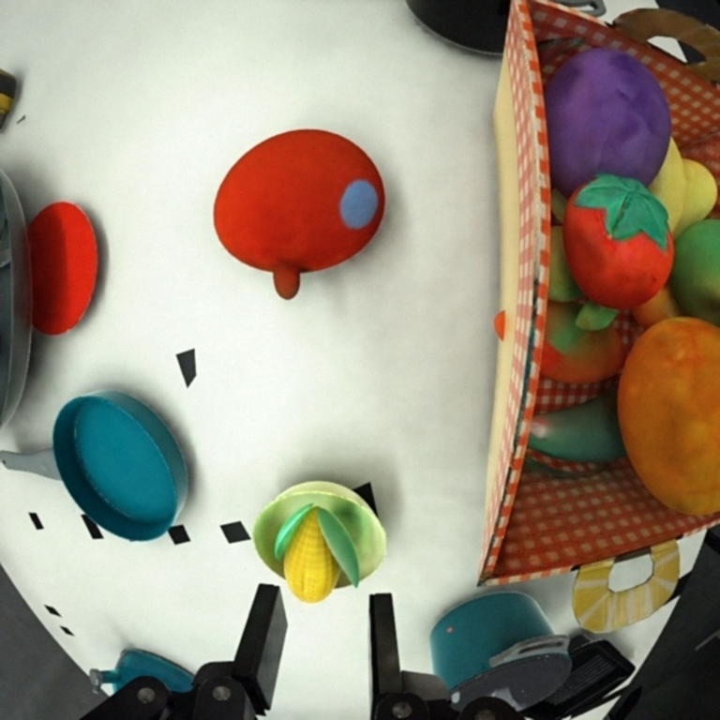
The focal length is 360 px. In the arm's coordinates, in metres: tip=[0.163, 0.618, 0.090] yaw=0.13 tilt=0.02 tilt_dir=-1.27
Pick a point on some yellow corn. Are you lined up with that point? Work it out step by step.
Yellow corn: pixel (320, 531)
Going straight down, the gripper lands at: (341, 454)
Error right in the picture ≈ -0.011 m
Error up in the picture ≈ -0.027 m
Picture right, in the arm's axes = (cos(yaw), sin(yaw)) = (cos(0.13), sin(0.13)) = (0.992, 0.130)
Picture up, in the arm's axes = (-sin(yaw), cos(yaw)) = (-0.130, 0.992)
Move = error right × picture right + error up × picture up = -0.011 × (0.992, 0.130) + (-0.027) × (-0.130, 0.992) = (-0.007, -0.028) m
New position = tip + move = (0.163, 0.618) + (-0.007, -0.028) = (0.156, 0.590) m
Length of the move = √((-0.007)² + (-0.028)²) = 0.029 m
Lined up (within 0.02 m)? 0.029 ≥ 0.02, so no
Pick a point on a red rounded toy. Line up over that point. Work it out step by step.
Red rounded toy: pixel (293, 228)
Going straight down, the gripper lands at: (341, 454)
Error right in the picture ≈ -0.015 m
Error up in the picture ≈ 0.126 m
Picture right, in the arm's axes = (cos(yaw), sin(yaw)) = (cos(0.13), sin(0.13)) = (0.992, 0.130)
Picture up, in the arm's axes = (-sin(yaw), cos(yaw)) = (-0.130, 0.992)
Move = error right × picture right + error up × picture up = -0.015 × (0.992, 0.130) + 0.126 × (-0.130, 0.992) = (-0.031, 0.123) m
New position = tip + move = (0.163, 0.618) + (-0.031, 0.123) = (0.132, 0.741) m
Length of the move = √((-0.031)² + 0.123²) = 0.127 m
Lined up before the move (within 0.02 m)? 0.127 ≥ 0.02, so no
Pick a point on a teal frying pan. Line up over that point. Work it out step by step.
Teal frying pan: pixel (134, 471)
Going straight down, the gripper lands at: (341, 454)
Error right in the picture ≈ -0.156 m
Error up in the picture ≈ -0.022 m
Picture right, in the arm's axes = (cos(yaw), sin(yaw)) = (cos(0.13), sin(0.13)) = (0.992, 0.130)
Picture up, in the arm's axes = (-sin(yaw), cos(yaw)) = (-0.130, 0.992)
Move = error right × picture right + error up × picture up = -0.156 × (0.992, 0.130) + (-0.022) × (-0.130, 0.992) = (-0.152, -0.042) m
New position = tip + move = (0.163, 0.618) + (-0.152, -0.042) = (0.011, 0.576) m
Length of the move = √((-0.152)² + (-0.042)²) = 0.158 m
Lined up before the move (within 0.02 m)? 0.158 ≥ 0.02, so no
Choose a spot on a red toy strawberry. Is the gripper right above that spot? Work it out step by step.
Red toy strawberry: pixel (622, 267)
Going straight down, the gripper lands at: (341, 454)
Error right in the picture ≈ 0.099 m
Error up in the picture ≈ 0.112 m
Picture right, in the arm's axes = (cos(yaw), sin(yaw)) = (cos(0.13), sin(0.13)) = (0.992, 0.130)
Picture up, in the arm's axes = (-sin(yaw), cos(yaw)) = (-0.130, 0.992)
Move = error right × picture right + error up × picture up = 0.099 × (0.992, 0.130) + 0.112 × (-0.130, 0.992) = (0.084, 0.124) m
New position = tip + move = (0.163, 0.618) + (0.084, 0.124) = (0.247, 0.742) m
Length of the move = √(0.084² + 0.124²) = 0.150 m
Lined up (within 0.02 m)? 0.150 ≥ 0.02, so no
